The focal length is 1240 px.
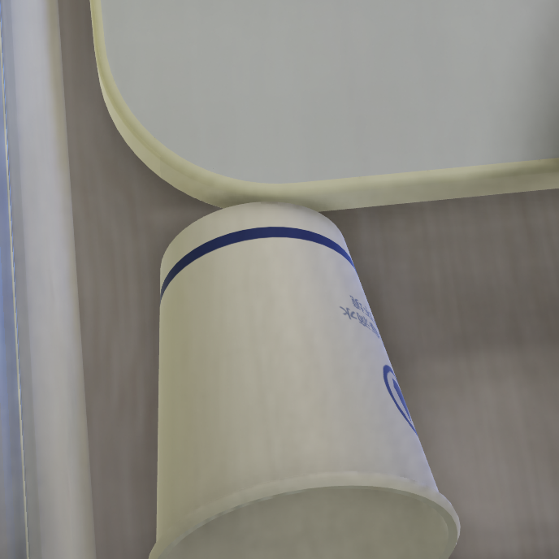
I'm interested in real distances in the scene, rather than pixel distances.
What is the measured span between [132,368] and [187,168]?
74 mm

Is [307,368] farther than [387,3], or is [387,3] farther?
[387,3]

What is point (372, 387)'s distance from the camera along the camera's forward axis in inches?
11.20

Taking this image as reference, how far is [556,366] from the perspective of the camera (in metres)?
0.37

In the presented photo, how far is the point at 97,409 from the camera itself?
35.8cm

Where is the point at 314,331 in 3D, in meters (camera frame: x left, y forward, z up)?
(-0.008, 0.289, -0.012)

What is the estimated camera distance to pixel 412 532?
305 millimetres

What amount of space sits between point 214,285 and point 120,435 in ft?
0.25

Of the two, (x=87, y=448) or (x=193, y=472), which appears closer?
(x=193, y=472)

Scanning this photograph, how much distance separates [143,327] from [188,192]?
5.7 centimetres

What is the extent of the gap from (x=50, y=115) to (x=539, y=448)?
16.8cm

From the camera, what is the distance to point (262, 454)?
0.27 m

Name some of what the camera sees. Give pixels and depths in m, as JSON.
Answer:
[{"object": "paper cup", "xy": [345, 473], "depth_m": 0.259}]

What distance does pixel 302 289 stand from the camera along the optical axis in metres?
0.30

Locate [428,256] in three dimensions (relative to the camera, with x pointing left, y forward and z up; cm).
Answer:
(-4.5, 37.8, 0.7)

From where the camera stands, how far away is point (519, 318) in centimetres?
37.4

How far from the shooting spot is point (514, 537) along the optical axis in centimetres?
35.3

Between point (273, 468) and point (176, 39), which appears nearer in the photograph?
point (273, 468)
